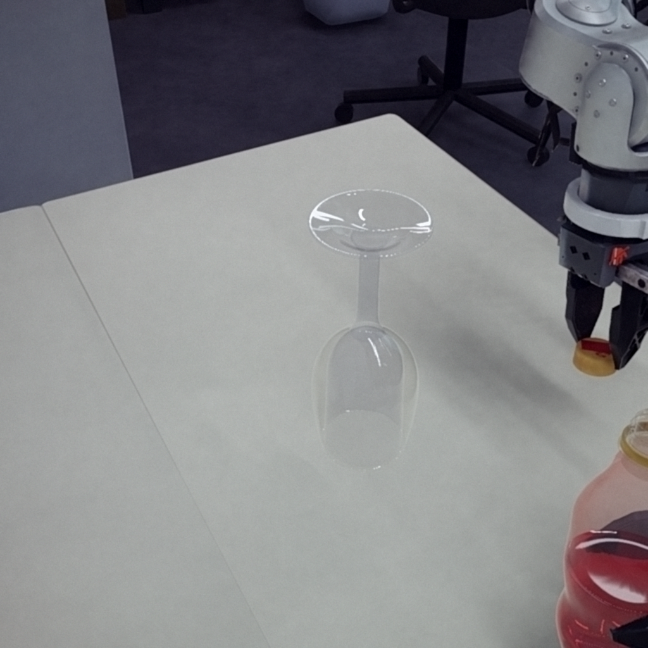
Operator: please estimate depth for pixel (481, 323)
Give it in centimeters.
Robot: 70.3 centimeters
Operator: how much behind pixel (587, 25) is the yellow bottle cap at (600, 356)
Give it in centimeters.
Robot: 8.8 centimeters
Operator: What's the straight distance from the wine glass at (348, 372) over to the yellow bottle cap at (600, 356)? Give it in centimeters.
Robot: 17.2 centimeters
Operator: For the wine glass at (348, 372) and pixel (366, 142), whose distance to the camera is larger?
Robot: Pixel (366, 142)
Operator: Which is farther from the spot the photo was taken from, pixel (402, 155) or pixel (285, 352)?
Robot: Pixel (402, 155)
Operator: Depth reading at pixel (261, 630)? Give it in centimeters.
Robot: 49.5 centimeters
